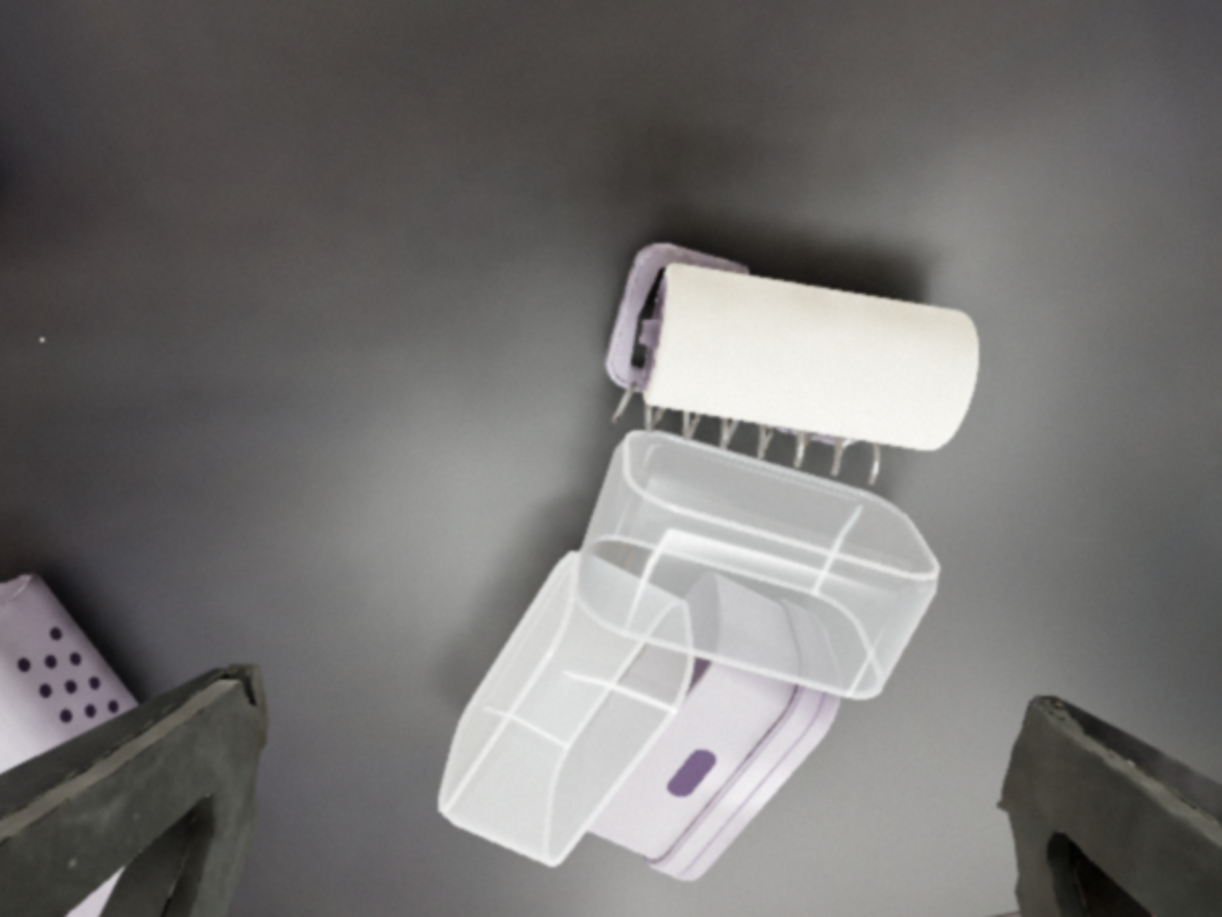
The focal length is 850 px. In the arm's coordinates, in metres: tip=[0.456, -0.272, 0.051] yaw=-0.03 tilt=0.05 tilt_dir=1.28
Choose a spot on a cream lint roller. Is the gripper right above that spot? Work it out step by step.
Cream lint roller: at (778, 371)
Spot straight below the gripper: (624, 387)
Offset right in the image ≈ 0.030 m
Offset up in the image ≈ 0.014 m
Image right, in the arm's axes = (cos(yaw), sin(yaw)) = (cos(-0.03), sin(-0.03)) = (1.000, -0.030)
Image up, in the arm's axes = (-sin(yaw), cos(yaw)) = (0.030, 1.000)
Move = offset right * image right + offset up * image up = 0.030 * (1.000, -0.030) + 0.014 * (0.030, 1.000) = (0.030, 0.013) m
Goal = tip + move = (0.456, -0.272) + (0.030, 0.013) = (0.486, -0.259) m
Length of the move = sqrt(0.030^2 + 0.013^2) = 0.033 m
Lined up (within 0.02 m)? 0.033 >= 0.02, so no
